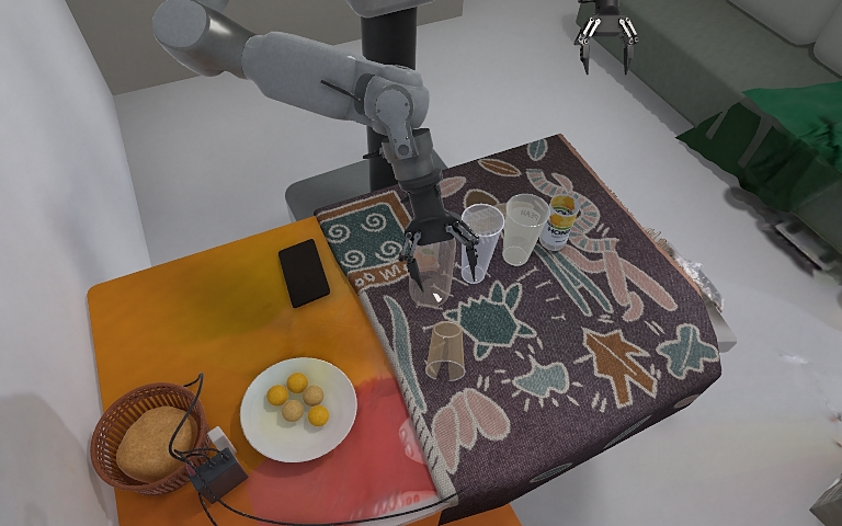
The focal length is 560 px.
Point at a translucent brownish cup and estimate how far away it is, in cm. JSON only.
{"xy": [445, 335], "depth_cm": 100.8}
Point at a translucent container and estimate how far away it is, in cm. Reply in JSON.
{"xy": [534, 210], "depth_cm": 112.5}
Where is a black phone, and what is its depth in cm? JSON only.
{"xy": [304, 263], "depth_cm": 116.9}
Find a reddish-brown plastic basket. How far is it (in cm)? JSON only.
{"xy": [161, 486], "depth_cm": 84.9}
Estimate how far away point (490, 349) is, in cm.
106.2
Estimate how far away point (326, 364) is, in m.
1.006
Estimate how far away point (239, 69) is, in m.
0.855
